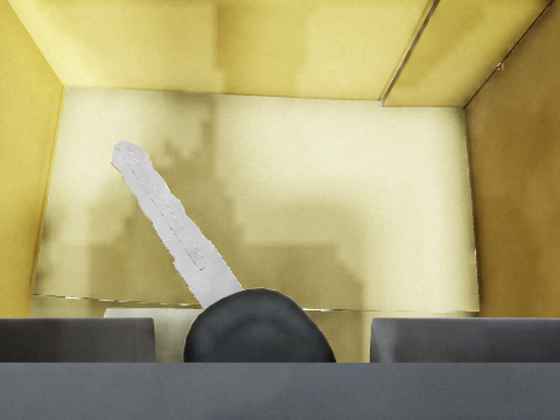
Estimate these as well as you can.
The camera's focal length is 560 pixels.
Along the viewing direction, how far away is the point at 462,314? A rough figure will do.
About 0.17 metres from the camera.
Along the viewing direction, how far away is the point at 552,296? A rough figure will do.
About 0.13 metres from the camera.
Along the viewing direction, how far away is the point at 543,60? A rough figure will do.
About 0.14 metres from the camera.
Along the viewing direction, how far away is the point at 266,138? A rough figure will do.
About 0.18 metres from the camera.
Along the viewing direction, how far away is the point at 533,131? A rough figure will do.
About 0.14 metres from the camera.
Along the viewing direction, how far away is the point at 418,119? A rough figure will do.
About 0.19 metres from the camera.
